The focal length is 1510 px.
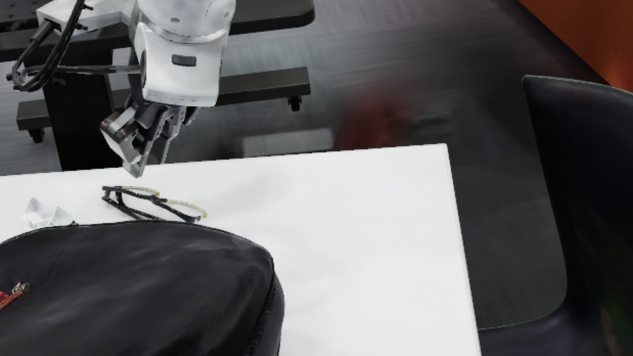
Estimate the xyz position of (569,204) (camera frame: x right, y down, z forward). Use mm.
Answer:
(277, 29, 1647)

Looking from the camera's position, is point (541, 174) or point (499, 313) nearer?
point (499, 313)

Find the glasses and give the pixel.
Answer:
(175, 206)

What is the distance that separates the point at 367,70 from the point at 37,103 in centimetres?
69.3

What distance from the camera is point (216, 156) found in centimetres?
296.3

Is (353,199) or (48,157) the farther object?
(48,157)

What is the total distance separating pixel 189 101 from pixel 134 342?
0.263 metres

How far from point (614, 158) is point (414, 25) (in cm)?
181.9

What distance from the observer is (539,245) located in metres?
2.631

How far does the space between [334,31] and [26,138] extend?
731 millimetres

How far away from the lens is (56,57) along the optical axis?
1.213m

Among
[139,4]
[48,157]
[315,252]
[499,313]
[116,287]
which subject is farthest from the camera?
[48,157]

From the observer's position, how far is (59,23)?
1.336 metres

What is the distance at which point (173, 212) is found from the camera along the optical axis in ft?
4.868

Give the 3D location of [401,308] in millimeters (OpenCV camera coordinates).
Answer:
(78, 119, 1376)

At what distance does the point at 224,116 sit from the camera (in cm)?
308.6

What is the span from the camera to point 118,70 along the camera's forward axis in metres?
1.327

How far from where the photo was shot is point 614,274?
5.317 ft
